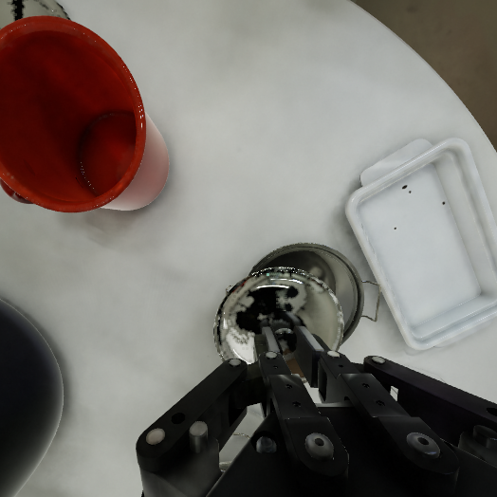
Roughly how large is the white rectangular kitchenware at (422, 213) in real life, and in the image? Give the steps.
Real span ≈ 17.5 cm
Edges: (393, 151), (477, 330)
Span in pixels = √((477 - 393)² + (330 - 151)²) = 198 px
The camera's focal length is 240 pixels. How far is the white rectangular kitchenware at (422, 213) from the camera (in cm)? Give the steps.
Distance from the camera = focal length × real span / span in pixels = 240 × 17.5 / 198 = 21.2 cm
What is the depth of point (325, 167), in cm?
20.5
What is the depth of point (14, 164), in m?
0.139
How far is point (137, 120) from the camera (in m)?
0.126
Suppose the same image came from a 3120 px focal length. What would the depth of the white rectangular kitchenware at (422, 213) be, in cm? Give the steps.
Distance from the camera = focal length × real span / span in pixels = 3120 × 17.5 / 198 = 275.8 cm
